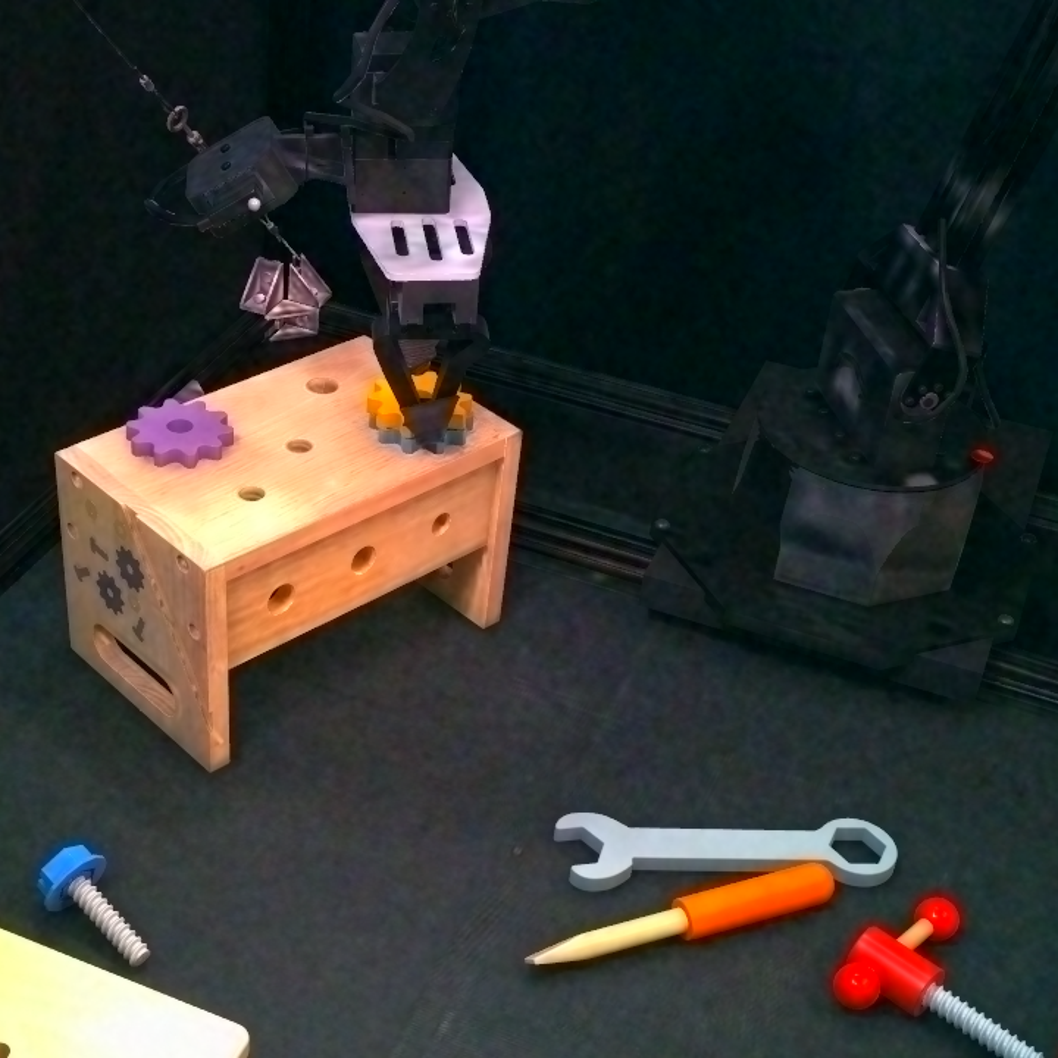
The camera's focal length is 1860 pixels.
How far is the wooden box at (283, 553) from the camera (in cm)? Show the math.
Physical size ≈ 25.3 cm
Edges: (70, 635), (518, 465)
Size in pixels = √((518 - 70)² + (635 - 465)²) = 479 px
Depth = focal length · physical size / size in pixels = 1860 · 25.3 / 479 = 98.2 cm
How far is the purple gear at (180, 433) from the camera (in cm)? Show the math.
Physical size ≈ 5.4 cm
Edges: (126, 430), (233, 436)
Size in pixels = √((233 - 126)² + (436 - 430)²) = 107 px
Depth = focal length · physical size / size in pixels = 1860 · 5.4 / 107 = 93.9 cm
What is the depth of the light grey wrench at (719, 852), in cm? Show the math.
Physical size ≈ 14.4 cm
Edges: (598, 852), (897, 852)
Size in pixels = 897 - 598 = 299 px
Depth = focal length · physical size / size in pixels = 1860 · 14.4 / 299 = 89.6 cm
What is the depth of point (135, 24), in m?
1.050
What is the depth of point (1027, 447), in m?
1.149
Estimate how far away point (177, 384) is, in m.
1.204
